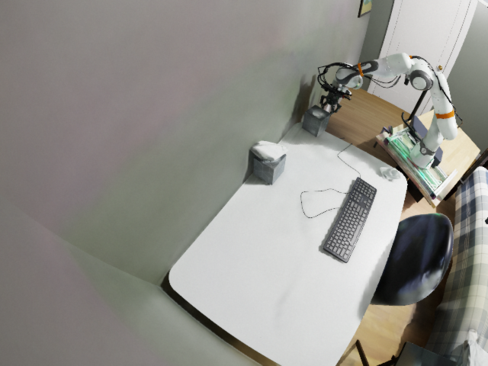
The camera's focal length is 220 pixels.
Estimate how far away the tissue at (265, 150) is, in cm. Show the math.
Real size ≈ 15.6 cm
Edge pixels: (250, 147), (283, 154)
Size in the image = √((283 - 250)² + (154 - 147)²) = 34 px
Distance from the camera = focal length × real size / size in the image = 220 × 15.6 / 34 = 100.9 cm
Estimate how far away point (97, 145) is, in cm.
36.2
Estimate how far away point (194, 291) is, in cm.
81.8
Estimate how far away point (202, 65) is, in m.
0.488
